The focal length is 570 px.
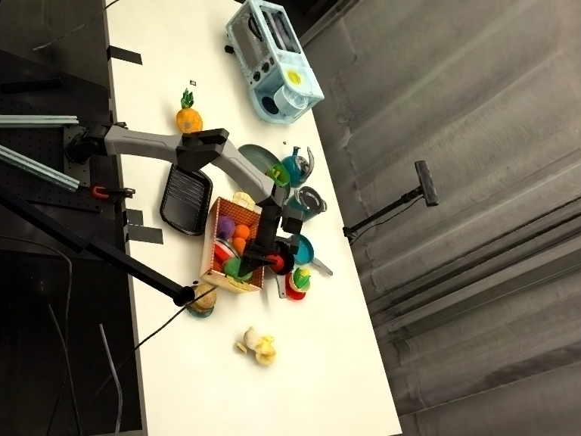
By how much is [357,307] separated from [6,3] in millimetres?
2150

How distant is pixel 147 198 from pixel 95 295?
2.561 feet

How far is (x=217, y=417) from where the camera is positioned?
58.51 inches

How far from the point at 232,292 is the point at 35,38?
5.778ft

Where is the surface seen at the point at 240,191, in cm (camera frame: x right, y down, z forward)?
(-17.0, -9.2, 193.8)

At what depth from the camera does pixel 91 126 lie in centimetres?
149.0

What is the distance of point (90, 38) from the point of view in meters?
2.884

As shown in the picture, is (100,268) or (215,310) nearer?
(215,310)

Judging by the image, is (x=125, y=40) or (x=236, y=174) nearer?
(x=236, y=174)

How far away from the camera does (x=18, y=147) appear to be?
1.465m

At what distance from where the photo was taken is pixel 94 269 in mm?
2308

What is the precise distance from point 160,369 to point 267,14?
144.3 centimetres

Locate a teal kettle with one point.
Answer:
(298, 176)

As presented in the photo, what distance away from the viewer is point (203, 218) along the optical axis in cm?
173.4

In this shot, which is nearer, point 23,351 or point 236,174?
point 236,174

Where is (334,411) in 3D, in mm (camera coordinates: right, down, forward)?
(136, 595, 1753)

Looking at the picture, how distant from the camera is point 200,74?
2089mm

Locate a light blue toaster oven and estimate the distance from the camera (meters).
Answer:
[254, 42], 2.151 meters

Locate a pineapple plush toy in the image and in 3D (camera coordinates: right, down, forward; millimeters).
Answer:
(185, 121), at (-340, -312, 1833)

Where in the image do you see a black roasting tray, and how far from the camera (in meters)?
[183, 201], 1.748 meters

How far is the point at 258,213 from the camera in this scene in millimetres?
1798
